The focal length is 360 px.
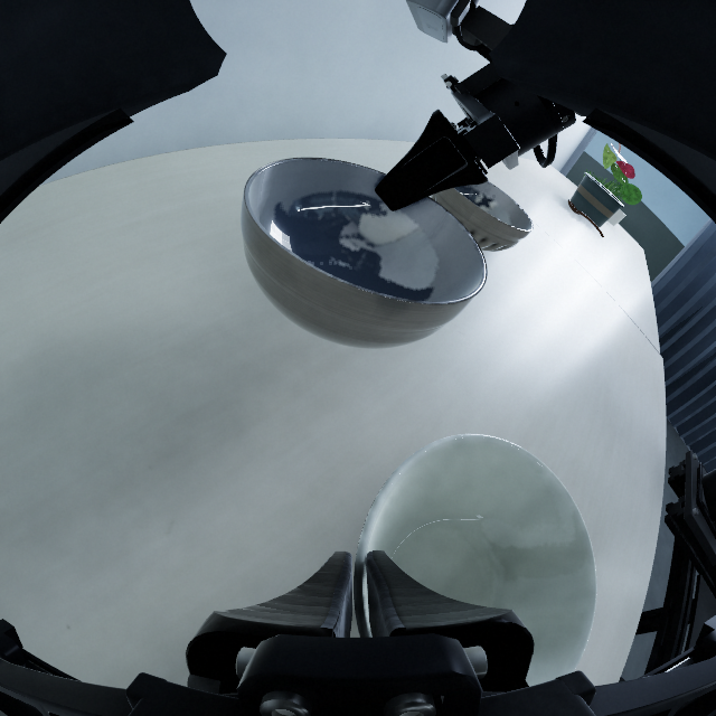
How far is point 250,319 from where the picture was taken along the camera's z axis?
243 mm

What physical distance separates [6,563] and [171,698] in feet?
0.607

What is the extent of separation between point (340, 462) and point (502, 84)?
24.6cm

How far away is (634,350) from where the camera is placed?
50.2 cm

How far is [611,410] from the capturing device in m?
0.356

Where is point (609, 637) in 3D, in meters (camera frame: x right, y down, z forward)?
(0.205, 0.228, 0.179)

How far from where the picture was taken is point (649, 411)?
403 millimetres

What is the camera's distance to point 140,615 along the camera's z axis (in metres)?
0.115

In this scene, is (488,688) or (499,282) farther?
(499,282)

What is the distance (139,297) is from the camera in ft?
0.713

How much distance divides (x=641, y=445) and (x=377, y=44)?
0.671 metres

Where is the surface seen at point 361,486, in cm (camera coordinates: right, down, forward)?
(0.2, 7.5, 20.1)

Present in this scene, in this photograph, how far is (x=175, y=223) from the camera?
0.895 ft

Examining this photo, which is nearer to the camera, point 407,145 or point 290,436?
point 290,436

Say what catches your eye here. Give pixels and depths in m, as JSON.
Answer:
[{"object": "potted plant", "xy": [630, 192], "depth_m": 1.264}, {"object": "grey bowl", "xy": [339, 225], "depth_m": 0.246}]

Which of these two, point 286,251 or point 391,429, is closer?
point 286,251

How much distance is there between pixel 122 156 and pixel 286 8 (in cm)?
25.7

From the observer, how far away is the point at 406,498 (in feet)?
0.501
